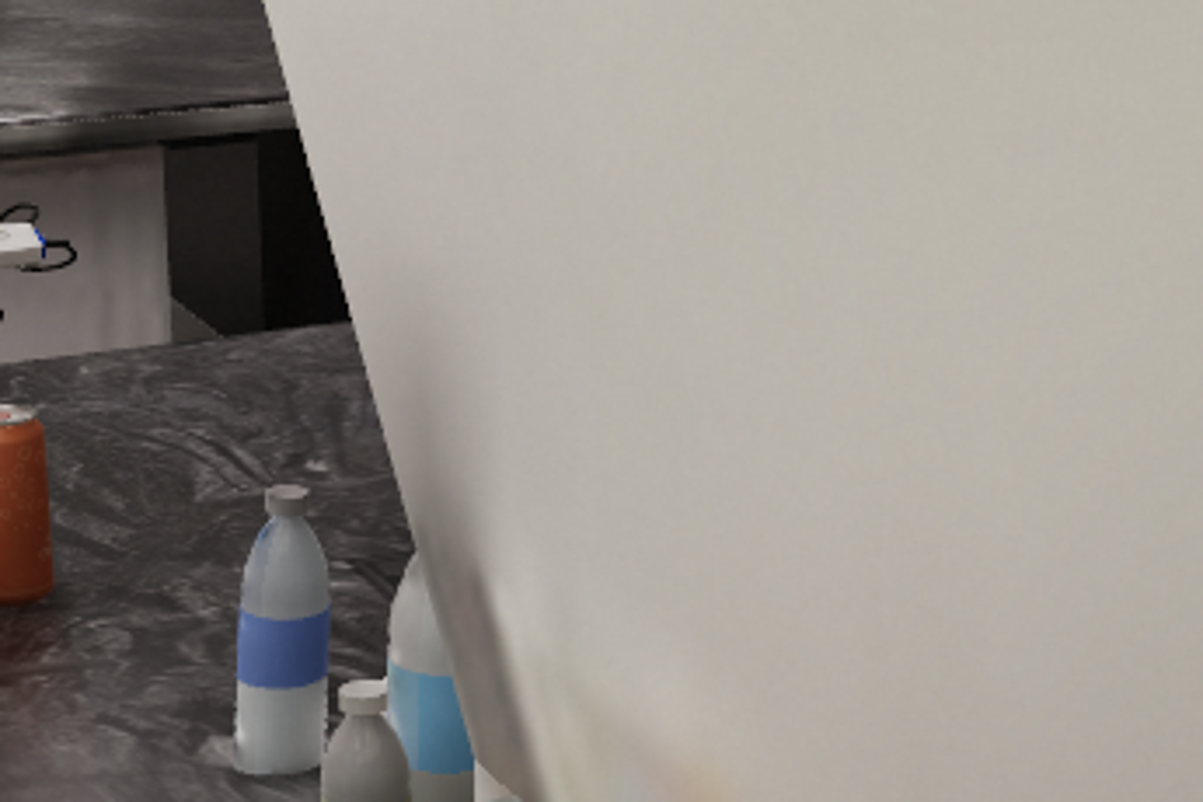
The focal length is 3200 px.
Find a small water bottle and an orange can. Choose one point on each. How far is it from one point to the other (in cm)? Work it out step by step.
Small water bottle: at (280, 671), depth ~ 224.1 cm
Orange can: at (1, 458), depth ~ 256.8 cm
Offset in the image plane ~ 28.2 cm
Depth offset = 256.8 - 224.1 = 32.7 cm
Straight-line distance = sqrt(offset in the image plane**2 + depth offset**2) = sqrt(28.2**2 + 32.7**2) = 43.2 cm
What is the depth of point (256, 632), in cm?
223.5
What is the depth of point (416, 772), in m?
2.05
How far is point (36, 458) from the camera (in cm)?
258.4
